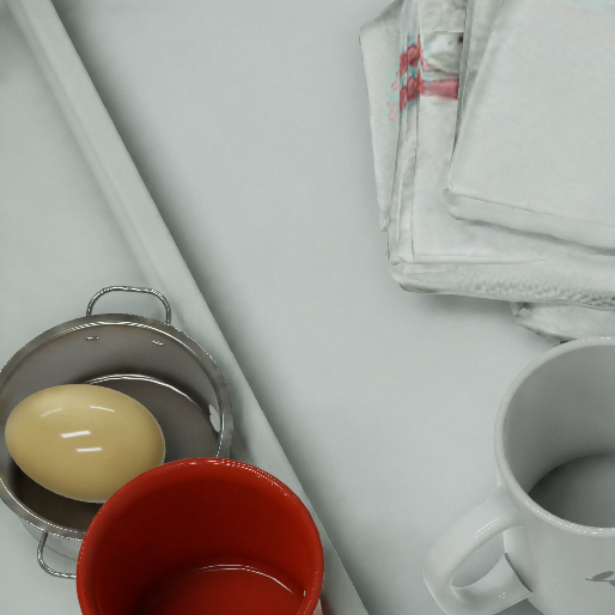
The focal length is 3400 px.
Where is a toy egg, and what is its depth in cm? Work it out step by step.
Location: (74, 450)
Opposite edges: (27, 474), (137, 402)
Span in pixels = sqrt((137 - 27)^2 + (474 - 402)^2) = 131 px
Physical span: about 5.1 cm
Depth = focal length * physical span / span in pixels = 3400 * 5.1 / 131 = 132.4 cm
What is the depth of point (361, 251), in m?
1.40
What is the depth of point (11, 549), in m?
1.33
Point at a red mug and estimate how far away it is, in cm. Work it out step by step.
Location: (152, 570)
Opposite edges: (76, 573), (324, 573)
Span in pixels = 324 - 76 = 248 px
Physical span: about 9.1 cm
Depth = focal length * physical span / span in pixels = 3400 * 9.1 / 248 = 124.8 cm
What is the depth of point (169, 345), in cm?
133.5
